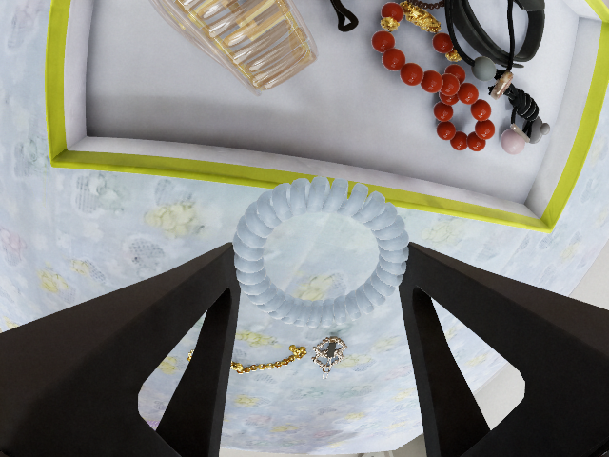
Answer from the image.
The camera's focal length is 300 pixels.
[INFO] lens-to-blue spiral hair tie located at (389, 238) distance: 3 inches
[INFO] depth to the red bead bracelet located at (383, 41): 4 inches
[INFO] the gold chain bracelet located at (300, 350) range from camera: 9 inches
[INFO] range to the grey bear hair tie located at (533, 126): 5 inches
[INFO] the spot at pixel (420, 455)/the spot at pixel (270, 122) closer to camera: The spot at pixel (270, 122)
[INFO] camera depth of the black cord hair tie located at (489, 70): 4 inches
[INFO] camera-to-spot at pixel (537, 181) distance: 6 inches
